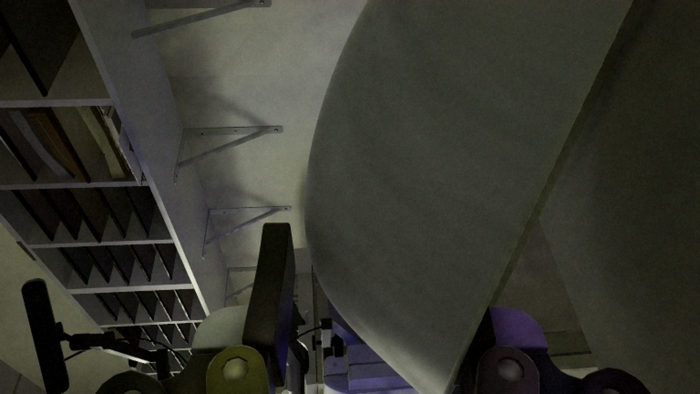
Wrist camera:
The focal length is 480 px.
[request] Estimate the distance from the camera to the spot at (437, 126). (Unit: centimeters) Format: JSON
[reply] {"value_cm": 9.6}
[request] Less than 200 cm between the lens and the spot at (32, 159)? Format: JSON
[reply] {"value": true}
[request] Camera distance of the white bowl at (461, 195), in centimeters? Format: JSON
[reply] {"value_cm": 9.3}
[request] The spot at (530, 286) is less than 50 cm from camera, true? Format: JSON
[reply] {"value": false}
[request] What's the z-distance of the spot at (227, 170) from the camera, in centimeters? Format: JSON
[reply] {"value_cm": 159.6}
